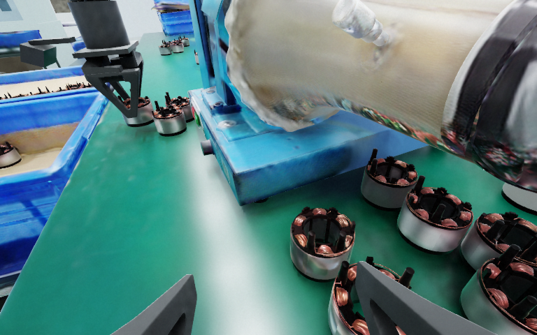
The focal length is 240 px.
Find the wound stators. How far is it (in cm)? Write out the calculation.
Location: (5, 154)
Opposite edges: (10, 145), (10, 166)
Apparent size = 166 - 145 = 21 px
Physical size ≈ 4.9 cm
Distance = focal length * physical size / apparent size = 240 * 4.9 / 21 = 56.0 cm
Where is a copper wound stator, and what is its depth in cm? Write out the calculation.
Location: (175, 120)
Opposite edges: (153, 120), (183, 113)
Apparent size = sqrt((183 - 153)^2 + (120 - 113)^2) = 31 px
Physical size ≈ 4.8 cm
Distance = focal length * physical size / apparent size = 240 * 4.8 / 31 = 37.2 cm
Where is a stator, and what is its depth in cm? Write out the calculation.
Location: (332, 225)
Opposite edges: (321, 282), (323, 208)
Apparent size = sqrt((323 - 321)^2 + (282 - 208)^2) = 74 px
Physical size ≈ 5.7 cm
Distance = focal length * physical size / apparent size = 240 * 5.7 / 74 = 18.5 cm
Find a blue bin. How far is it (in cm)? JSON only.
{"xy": [8, 80], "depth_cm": 82.1}
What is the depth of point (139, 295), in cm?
18.7
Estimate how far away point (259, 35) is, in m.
0.201
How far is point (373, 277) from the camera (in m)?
0.089
